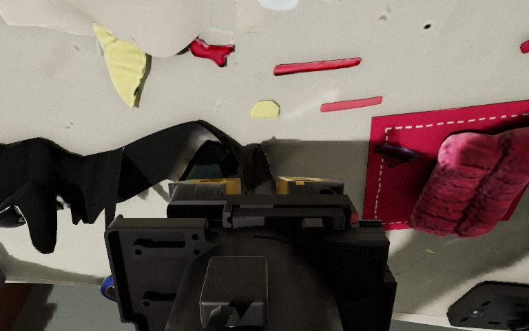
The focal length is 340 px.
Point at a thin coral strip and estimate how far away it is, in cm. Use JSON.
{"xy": [348, 105], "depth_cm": 18.6}
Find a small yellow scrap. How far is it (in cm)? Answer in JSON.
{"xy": [120, 61], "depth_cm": 16.8}
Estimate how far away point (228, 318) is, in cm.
6.4
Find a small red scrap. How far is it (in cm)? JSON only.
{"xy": [200, 52], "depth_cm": 16.6}
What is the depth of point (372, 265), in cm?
12.4
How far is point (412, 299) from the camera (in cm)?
34.5
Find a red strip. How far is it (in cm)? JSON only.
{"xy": [312, 67], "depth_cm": 17.1}
